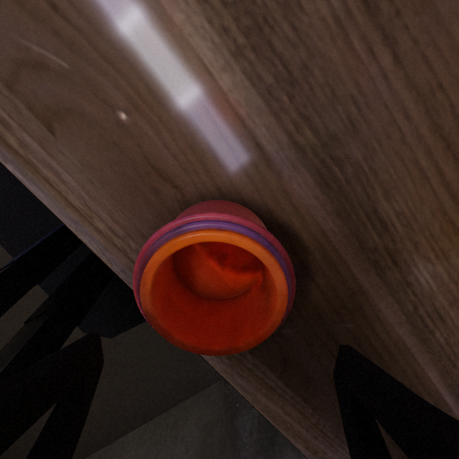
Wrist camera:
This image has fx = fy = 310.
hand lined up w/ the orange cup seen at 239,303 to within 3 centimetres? Yes.
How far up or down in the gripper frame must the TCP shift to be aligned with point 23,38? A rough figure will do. 10 centimetres up.
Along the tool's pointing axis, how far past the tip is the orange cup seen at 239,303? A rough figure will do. 5 centimetres.
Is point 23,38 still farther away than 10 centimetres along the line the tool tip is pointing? No.
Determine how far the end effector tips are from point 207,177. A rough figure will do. 9 centimetres.
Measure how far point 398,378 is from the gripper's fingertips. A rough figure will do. 16 centimetres.
